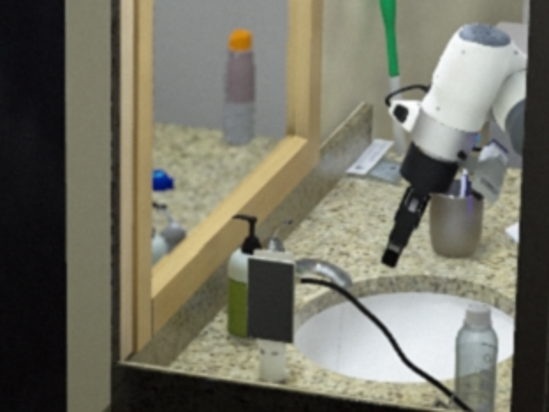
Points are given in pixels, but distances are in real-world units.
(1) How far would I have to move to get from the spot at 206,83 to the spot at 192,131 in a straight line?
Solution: 0.08 meters
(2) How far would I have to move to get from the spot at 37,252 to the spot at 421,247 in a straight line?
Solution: 1.09 meters
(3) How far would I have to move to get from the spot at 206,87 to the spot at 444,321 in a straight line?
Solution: 0.60 meters
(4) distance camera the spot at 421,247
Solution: 5.13 meters
